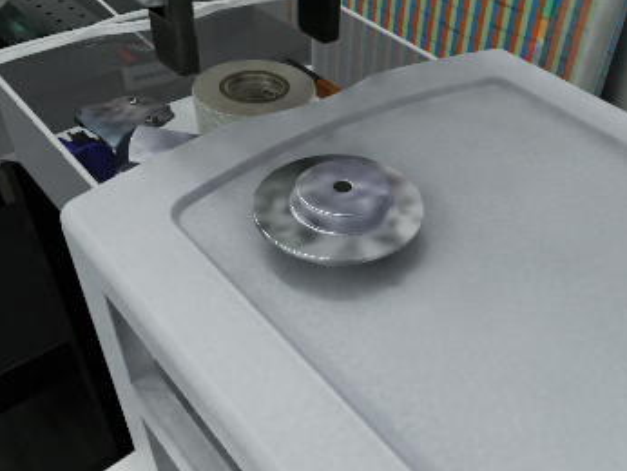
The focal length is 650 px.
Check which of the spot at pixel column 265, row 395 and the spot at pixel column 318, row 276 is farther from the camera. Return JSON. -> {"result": "spot at pixel column 318, row 276"}
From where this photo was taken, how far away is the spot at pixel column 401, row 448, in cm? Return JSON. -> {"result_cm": 12.8}
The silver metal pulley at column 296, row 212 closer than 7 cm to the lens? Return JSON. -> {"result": false}
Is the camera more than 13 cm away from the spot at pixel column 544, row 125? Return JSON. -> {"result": true}
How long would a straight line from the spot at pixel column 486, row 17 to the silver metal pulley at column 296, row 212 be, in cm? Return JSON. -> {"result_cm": 123.4}
